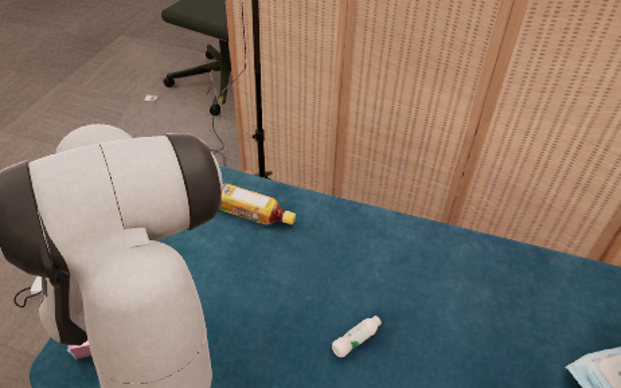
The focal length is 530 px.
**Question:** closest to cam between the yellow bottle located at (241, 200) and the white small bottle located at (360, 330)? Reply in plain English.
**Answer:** That would be the white small bottle.

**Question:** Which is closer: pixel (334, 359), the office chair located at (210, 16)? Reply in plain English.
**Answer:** Pixel (334, 359) is the nearer one.

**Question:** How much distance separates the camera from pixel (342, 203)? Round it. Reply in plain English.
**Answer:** Looks like 1.4 metres.

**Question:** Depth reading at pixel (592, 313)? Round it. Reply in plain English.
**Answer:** Approximately 1.2 metres.

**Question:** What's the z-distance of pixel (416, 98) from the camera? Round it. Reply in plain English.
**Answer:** Estimated at 1.7 metres.

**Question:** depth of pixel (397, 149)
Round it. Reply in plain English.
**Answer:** Estimated at 1.8 metres.

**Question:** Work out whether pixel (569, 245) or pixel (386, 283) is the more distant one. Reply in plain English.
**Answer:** Pixel (569, 245) is further away.

